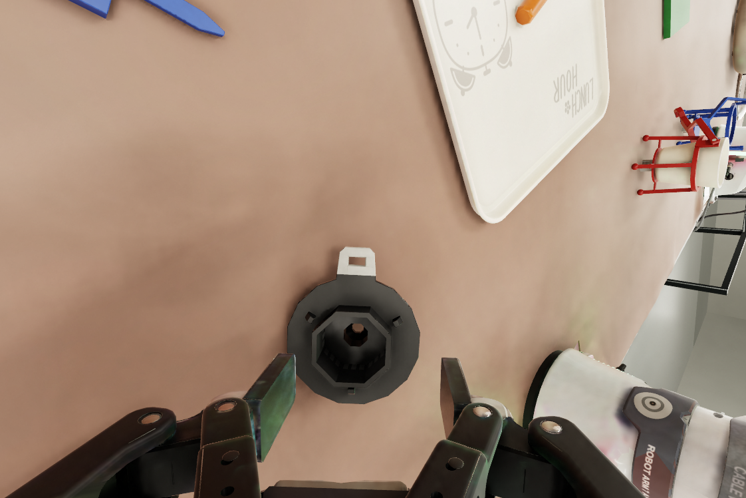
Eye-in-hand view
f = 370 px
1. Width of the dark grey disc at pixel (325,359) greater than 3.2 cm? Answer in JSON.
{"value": true}
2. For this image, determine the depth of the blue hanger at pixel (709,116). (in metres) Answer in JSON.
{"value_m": 0.718}
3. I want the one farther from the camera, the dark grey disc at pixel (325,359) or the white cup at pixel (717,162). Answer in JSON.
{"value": "white cup"}
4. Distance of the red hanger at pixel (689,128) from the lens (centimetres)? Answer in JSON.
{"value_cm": 61.9}
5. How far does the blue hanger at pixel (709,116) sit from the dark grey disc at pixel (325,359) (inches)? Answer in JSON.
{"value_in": 34.8}
